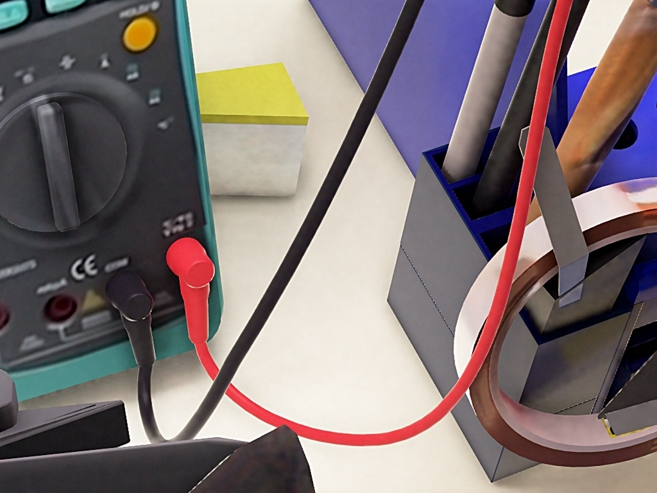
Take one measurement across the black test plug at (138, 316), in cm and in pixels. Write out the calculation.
Physical size ~ 2.6 cm
Edges: (118, 272), (155, 354)
Apparent size = sqrt((155 - 118)**2 + (354 - 272)**2) = 90 px
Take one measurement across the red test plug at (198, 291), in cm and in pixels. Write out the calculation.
Physical size ~ 2.5 cm
Edges: (182, 238), (208, 324)
Apparent size = sqrt((208 - 182)**2 + (324 - 238)**2) = 90 px
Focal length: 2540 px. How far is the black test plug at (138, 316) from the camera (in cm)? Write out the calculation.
Depth = focal length * physical size / apparent size = 2540 * 2.6 / 90 = 73.4 cm
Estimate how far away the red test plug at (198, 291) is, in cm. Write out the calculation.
Depth = focal length * physical size / apparent size = 2540 * 2.5 / 90 = 70.6 cm
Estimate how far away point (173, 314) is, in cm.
70.4
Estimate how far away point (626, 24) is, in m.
0.624
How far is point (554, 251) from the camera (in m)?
0.621
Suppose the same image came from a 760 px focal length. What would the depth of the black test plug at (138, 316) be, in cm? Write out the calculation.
Depth = focal length * physical size / apparent size = 760 * 2.6 / 90 = 22.0 cm
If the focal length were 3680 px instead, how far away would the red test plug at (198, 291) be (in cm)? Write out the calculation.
Depth = focal length * physical size / apparent size = 3680 * 2.5 / 90 = 102.2 cm
